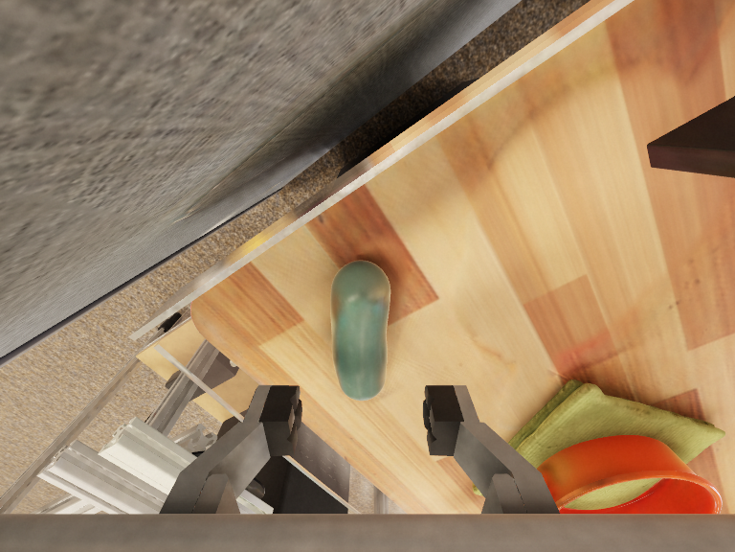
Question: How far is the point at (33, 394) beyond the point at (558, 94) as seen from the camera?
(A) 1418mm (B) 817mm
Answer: B

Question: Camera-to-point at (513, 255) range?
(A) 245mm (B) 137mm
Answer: B

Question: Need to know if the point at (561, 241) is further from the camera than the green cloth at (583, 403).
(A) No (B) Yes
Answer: A

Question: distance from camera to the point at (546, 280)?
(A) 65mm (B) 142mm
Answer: B

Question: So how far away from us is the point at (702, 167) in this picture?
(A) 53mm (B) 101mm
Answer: B

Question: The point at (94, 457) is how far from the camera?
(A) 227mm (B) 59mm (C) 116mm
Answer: A

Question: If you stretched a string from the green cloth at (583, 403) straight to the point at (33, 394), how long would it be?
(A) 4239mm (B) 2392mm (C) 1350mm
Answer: C

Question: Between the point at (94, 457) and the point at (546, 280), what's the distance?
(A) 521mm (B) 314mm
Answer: B

